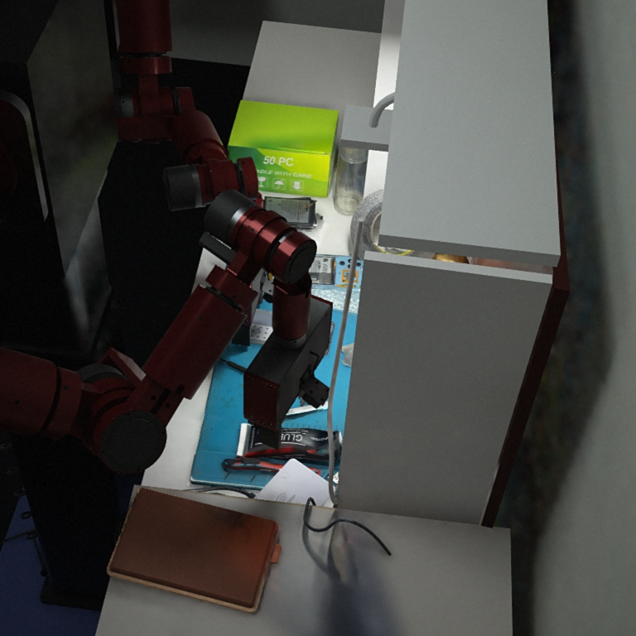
depth reading for the green carton near (x=286, y=149):
180.6 cm
distance between the green carton near (x=286, y=149) and the brown flat case near (x=170, y=544):
76.9 cm
the brown flat case near (x=170, y=544) depth from viewpoint:
128.9 cm
depth reading for the surface at (x=65, y=252):
133.5 cm
